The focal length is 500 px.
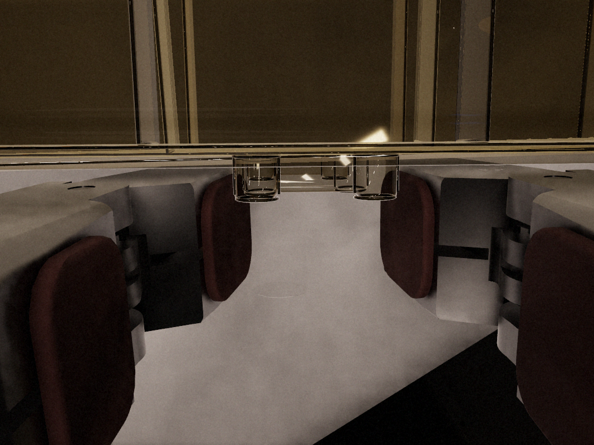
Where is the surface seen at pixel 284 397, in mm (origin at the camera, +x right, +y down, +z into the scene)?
(-5, 70, 200)

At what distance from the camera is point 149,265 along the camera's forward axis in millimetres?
110

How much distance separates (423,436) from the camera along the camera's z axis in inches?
13.11

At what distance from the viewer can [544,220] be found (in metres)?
0.073

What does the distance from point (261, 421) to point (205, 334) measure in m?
0.044

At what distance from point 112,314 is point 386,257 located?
3.30 inches

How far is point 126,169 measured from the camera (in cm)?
18.3

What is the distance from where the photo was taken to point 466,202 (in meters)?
0.106

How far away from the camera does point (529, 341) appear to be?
0.243 ft

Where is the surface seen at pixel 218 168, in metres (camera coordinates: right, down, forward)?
(-0.021, -0.014, 0.133)

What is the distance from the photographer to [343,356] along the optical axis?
19.9 cm

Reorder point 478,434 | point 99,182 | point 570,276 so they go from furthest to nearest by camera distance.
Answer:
point 478,434 → point 99,182 → point 570,276

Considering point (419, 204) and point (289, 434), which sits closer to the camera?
point (419, 204)

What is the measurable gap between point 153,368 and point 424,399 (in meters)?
0.243

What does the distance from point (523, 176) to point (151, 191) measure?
0.076 metres

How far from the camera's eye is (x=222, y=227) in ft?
0.394

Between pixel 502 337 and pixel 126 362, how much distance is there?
72 mm

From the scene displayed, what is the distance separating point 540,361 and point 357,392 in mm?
140

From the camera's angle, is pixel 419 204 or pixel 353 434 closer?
pixel 419 204

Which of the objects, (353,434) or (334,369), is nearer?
(334,369)

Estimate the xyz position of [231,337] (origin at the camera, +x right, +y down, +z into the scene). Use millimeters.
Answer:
(-26, 45, 195)

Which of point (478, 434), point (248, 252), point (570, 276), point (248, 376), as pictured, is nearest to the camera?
point (570, 276)

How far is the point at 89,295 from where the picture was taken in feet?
0.216
